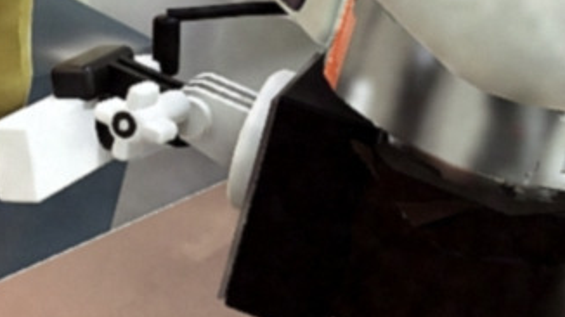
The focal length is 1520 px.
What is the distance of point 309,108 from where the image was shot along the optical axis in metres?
0.372

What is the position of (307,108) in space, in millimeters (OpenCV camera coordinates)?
(6, -12, 372)

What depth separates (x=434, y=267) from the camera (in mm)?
362

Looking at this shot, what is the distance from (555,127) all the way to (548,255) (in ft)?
0.133

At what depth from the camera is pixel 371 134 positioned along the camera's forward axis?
14.56 inches

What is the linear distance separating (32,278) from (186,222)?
111 mm

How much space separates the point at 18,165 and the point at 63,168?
1.5 centimetres

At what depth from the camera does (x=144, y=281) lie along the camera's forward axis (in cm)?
69.3

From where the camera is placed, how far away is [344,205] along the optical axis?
0.378 meters

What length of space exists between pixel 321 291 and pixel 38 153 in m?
0.080

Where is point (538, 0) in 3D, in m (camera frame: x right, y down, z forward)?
(0.034, -0.021, 0.205)

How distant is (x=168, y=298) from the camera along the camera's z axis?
0.685 m

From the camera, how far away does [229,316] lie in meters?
0.687

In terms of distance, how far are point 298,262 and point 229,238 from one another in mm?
370

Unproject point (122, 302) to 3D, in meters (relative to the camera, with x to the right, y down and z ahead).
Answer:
(-0.071, 0.064, 0.671)

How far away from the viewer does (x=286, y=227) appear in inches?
15.13

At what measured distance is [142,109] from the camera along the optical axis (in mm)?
372
